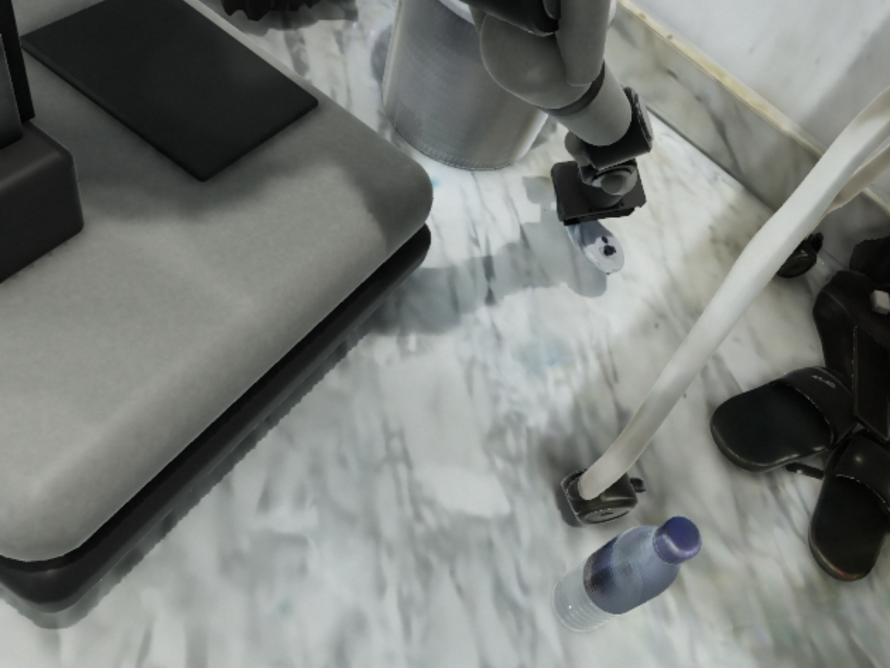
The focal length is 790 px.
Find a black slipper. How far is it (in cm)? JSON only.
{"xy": [783, 415], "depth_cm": 100.6}
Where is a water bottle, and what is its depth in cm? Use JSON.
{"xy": [588, 585], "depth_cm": 70.4}
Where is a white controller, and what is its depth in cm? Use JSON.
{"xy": [603, 245], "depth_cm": 95.6}
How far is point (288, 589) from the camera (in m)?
0.700
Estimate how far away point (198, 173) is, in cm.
64.9
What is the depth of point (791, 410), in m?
1.017
